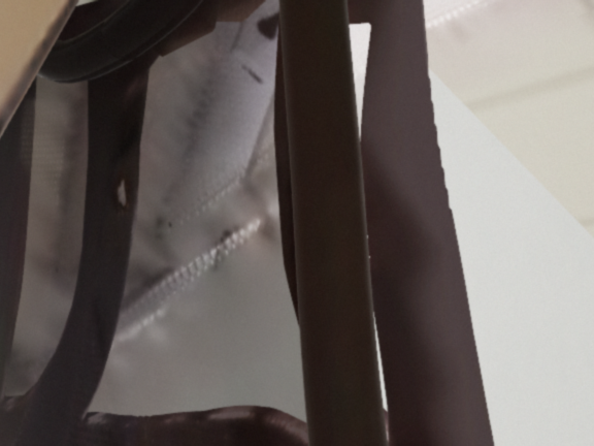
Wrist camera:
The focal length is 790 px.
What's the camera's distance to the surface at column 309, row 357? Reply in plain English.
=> About 0.355 metres from the camera.
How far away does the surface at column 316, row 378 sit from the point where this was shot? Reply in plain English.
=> The surface at column 316, row 378 sits about 0.349 metres away.
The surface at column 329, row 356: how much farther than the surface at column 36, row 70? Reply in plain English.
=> Close to 0.075 metres.
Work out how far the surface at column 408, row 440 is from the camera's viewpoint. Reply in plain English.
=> The camera is 0.397 metres from the surface at column 408, row 440.
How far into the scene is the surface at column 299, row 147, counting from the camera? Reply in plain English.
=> Somewhere near 0.384 metres.
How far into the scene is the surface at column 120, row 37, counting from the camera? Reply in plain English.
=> Roughly 0.571 metres.
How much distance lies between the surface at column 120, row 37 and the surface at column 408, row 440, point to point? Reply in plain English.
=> Around 0.352 metres.
